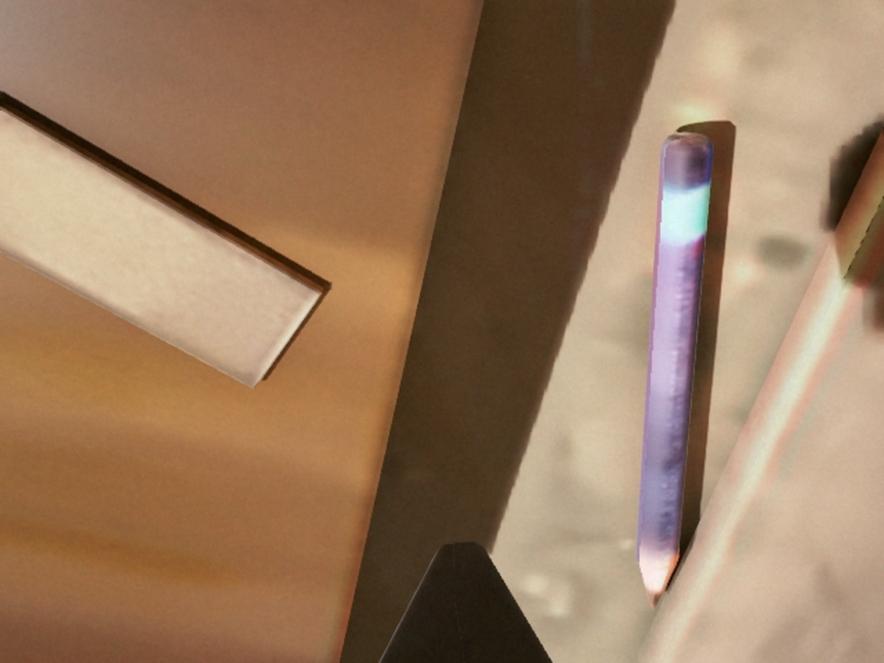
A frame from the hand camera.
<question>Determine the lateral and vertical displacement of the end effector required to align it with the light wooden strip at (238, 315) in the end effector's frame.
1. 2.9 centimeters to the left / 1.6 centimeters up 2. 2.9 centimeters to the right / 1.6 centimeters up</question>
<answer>1</answer>
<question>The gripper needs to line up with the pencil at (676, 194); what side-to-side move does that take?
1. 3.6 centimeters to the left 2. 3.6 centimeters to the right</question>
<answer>2</answer>
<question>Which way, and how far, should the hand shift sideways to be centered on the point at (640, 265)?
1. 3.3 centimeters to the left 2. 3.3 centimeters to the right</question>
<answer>2</answer>
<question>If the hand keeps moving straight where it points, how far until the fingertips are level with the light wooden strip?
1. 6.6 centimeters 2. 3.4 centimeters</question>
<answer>2</answer>
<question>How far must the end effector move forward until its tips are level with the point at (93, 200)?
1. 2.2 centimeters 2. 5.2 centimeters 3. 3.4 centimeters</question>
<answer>3</answer>
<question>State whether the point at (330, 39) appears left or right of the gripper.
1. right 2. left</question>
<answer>2</answer>
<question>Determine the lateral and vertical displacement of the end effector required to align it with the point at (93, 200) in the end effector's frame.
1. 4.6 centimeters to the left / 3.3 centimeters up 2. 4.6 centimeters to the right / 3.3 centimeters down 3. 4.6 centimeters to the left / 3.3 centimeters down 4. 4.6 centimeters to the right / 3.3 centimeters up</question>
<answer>1</answer>
